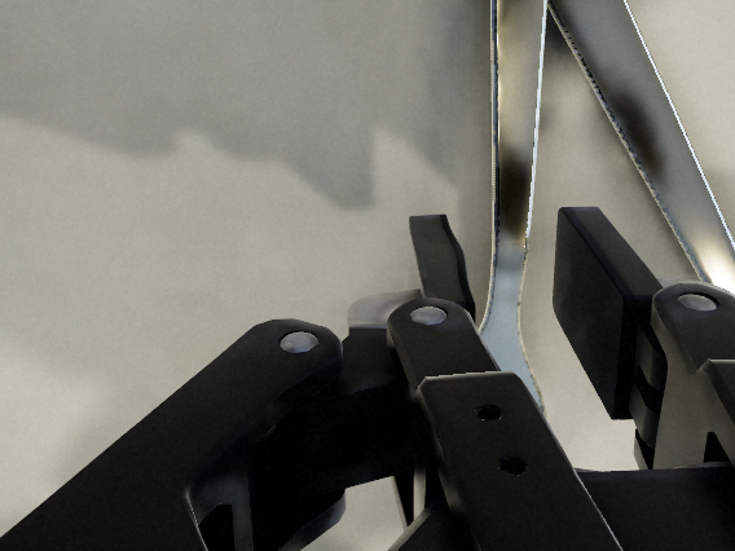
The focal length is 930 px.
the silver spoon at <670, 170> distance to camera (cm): 19
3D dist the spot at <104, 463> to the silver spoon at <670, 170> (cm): 14
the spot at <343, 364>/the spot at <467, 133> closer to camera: spot at <343, 364>
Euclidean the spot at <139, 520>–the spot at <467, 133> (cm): 12
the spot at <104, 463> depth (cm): 10
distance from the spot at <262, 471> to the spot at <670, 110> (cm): 11
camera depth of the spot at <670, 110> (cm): 19
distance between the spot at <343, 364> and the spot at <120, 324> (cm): 10
